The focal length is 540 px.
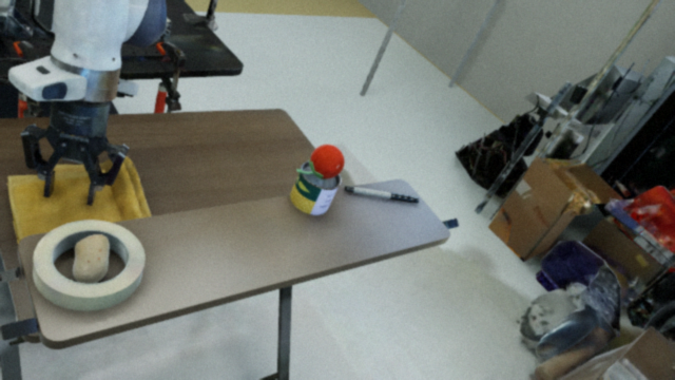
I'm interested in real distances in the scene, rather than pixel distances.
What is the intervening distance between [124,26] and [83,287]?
351 mm

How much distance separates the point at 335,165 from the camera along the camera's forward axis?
78.1cm

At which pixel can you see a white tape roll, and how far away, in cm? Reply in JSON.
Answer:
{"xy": [52, 243], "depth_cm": 59.3}

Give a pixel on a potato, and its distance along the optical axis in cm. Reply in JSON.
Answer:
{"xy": [97, 263], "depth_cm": 59.1}

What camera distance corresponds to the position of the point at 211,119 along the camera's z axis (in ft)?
3.744

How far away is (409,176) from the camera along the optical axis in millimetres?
2577

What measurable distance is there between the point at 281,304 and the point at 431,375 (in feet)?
2.183

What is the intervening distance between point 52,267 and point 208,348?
1033 mm

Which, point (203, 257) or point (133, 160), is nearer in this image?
point (203, 257)

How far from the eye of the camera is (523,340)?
2012 mm

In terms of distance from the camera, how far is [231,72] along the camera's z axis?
1202 millimetres

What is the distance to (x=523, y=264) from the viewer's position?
2.371 m

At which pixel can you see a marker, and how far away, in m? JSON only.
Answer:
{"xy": [354, 191], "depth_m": 0.898}

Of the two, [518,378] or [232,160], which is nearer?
[232,160]

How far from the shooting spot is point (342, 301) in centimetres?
184.2

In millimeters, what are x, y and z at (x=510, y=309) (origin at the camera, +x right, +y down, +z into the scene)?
(683, 471, 2116)

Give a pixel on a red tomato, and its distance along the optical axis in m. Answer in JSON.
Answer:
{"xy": [325, 167], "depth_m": 0.777}

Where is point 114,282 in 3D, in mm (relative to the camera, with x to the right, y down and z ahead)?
(-243, 100, 585)

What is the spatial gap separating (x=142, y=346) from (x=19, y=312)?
84.3cm

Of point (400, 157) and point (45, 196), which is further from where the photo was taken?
point (400, 157)

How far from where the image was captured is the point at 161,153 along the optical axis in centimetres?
100.5
